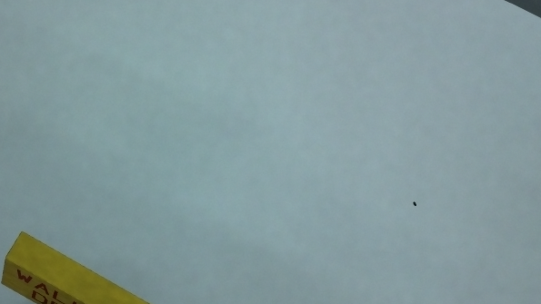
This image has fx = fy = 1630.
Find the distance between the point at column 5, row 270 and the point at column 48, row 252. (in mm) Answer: 19
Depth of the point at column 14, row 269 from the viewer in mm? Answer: 495
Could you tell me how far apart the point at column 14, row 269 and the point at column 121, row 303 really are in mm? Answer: 35
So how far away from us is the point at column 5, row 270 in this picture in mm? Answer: 502
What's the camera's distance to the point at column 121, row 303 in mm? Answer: 491
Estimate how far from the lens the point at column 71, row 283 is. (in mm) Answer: 490
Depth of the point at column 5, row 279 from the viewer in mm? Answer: 511
